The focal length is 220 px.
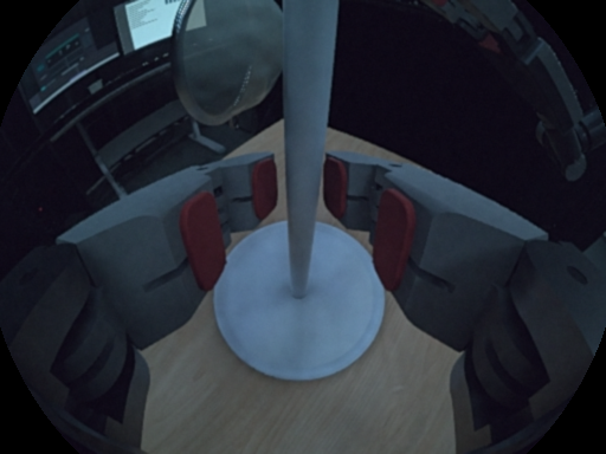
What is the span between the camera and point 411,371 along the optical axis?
198 millimetres

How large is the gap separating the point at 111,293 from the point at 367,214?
10.4cm

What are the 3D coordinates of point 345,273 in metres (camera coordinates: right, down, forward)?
(0.052, 0.058, 0.264)

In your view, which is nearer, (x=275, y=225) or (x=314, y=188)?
(x=314, y=188)

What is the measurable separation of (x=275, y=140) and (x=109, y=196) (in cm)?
161.2

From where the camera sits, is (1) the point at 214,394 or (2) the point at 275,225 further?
(2) the point at 275,225

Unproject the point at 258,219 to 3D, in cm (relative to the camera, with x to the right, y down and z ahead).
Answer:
(-2.3, -0.4, 11.5)

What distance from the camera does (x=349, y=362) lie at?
200 mm

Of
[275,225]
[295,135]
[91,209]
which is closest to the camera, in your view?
[295,135]

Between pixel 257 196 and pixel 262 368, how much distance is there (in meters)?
0.19

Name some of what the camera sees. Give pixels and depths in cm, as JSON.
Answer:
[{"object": "white hook stand", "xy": [316, 316], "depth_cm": 23.3}, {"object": "small mesh strainer", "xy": [238, 53], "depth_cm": 5.0}]

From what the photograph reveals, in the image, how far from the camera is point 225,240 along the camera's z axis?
0.10 m

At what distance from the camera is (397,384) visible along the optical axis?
191mm

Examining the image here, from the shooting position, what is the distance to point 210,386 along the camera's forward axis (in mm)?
188

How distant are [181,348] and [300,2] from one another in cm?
31.1

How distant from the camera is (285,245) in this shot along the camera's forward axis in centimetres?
28.8

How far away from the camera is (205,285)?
0.06 m

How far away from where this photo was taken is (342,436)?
0.516ft
